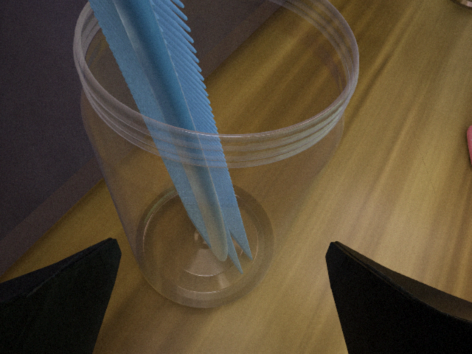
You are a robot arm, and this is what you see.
**Question:** In a straight line, how far is pixel (436, 261) from the fingertips? Round it. Reply in plain English.
**Answer:** approx 18 centimeters

**Question:** In a straight line, how far is pixel (94, 234) from the fingertips? Round it. Reply in plain English.
**Answer:** approx 12 centimeters

**Question:** In a straight line, how far is pixel (414, 259) from the fingertips? Round it. Reply in plain English.
**Answer:** approx 16 centimeters

